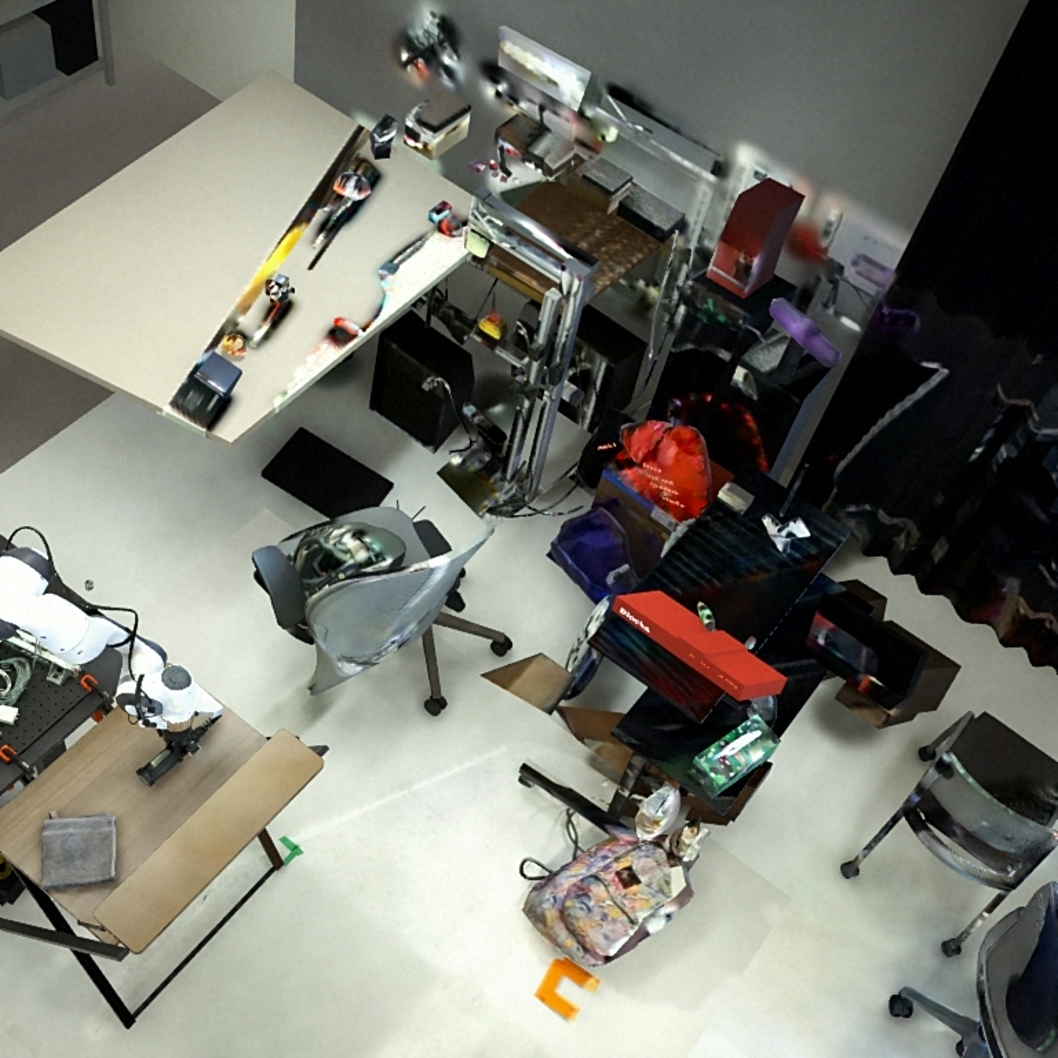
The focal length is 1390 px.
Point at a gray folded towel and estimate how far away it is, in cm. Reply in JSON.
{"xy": [62, 863], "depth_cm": 327.5}
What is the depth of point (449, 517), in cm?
496.8
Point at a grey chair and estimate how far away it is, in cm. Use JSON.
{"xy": [360, 608], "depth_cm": 377.2}
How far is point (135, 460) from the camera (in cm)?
490.1
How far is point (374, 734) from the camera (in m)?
4.415
